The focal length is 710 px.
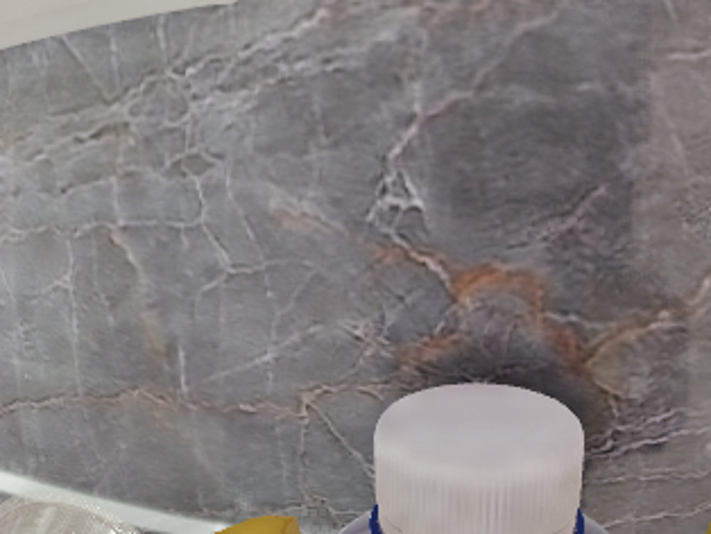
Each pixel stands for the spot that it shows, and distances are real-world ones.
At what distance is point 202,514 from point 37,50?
10.2 cm

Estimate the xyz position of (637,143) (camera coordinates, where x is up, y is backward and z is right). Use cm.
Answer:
(2.2, -11.6, 4.9)

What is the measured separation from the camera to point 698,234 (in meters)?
0.117

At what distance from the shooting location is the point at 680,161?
4.53 inches

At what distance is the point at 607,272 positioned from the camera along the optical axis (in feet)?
0.398

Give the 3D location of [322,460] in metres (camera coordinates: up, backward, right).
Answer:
(-0.039, -0.138, -0.007)

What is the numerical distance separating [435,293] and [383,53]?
0.143 feet

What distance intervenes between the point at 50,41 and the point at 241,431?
0.086 m

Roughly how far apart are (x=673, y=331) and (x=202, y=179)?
0.092 metres

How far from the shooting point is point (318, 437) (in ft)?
0.450

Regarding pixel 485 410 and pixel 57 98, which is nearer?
pixel 485 410

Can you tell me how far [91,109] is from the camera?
0.424 ft

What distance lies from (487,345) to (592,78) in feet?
0.170

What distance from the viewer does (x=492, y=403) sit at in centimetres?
10.7

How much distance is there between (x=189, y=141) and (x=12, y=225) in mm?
45

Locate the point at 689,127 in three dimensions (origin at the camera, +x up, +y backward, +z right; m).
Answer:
(0.025, -0.113, 0.059)

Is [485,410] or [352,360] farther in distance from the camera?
[352,360]

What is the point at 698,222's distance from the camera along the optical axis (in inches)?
4.60

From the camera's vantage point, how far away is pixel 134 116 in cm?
12.8

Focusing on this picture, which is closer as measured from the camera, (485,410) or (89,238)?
(485,410)

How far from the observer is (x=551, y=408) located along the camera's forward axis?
0.341 ft
